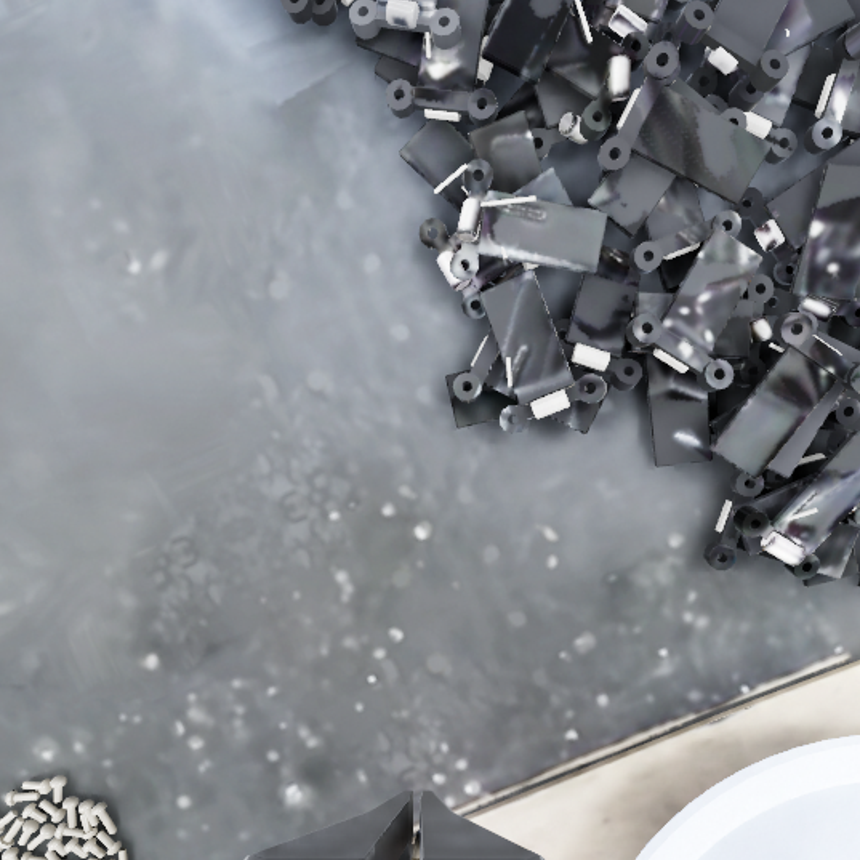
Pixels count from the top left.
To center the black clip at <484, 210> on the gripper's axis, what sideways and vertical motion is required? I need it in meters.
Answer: 0.018 meters right, 0.164 meters up
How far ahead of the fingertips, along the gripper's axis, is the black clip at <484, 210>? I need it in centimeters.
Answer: 1.7 centimeters
